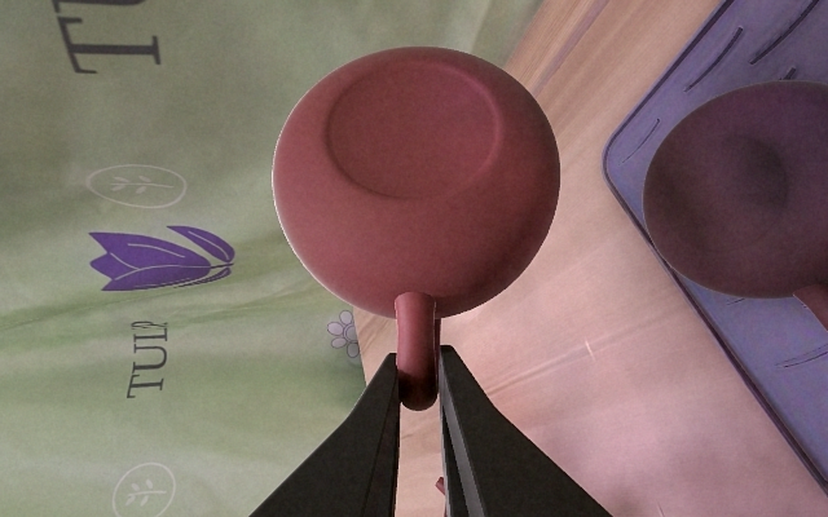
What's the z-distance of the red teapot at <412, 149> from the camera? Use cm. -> 10.2 cm.
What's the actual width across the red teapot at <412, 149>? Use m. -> I'd put it at 0.071 m.
